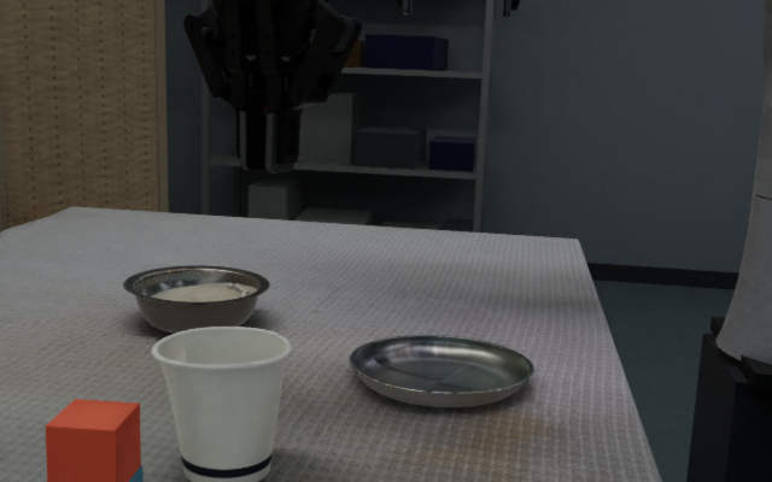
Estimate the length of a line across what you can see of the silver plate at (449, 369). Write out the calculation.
Actual size ≈ 13.8 cm
Opposite edges: (356, 371), (534, 371)
Size in the image = 534 - 356 = 178 px
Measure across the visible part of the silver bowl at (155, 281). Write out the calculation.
Actual size ≈ 11.5 cm
Opposite edges: (137, 303), (267, 289)
Size in the image = √((267 - 137)² + (303 - 289)²) = 131 px
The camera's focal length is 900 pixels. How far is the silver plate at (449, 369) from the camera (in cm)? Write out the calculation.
Depth = focal length × actual size / size in the image = 900 × 13.8 / 178 = 69.8 cm
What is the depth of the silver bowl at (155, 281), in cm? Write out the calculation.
Depth = focal length × actual size / size in the image = 900 × 11.5 / 131 = 79.0 cm
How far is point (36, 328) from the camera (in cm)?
80.4
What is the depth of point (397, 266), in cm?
110.2
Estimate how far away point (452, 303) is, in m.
0.945
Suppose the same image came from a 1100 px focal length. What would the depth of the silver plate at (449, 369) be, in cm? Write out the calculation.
Depth = focal length × actual size / size in the image = 1100 × 13.8 / 178 = 85.3 cm
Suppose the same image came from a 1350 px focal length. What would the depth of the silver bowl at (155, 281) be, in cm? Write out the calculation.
Depth = focal length × actual size / size in the image = 1350 × 11.5 / 131 = 118.5 cm
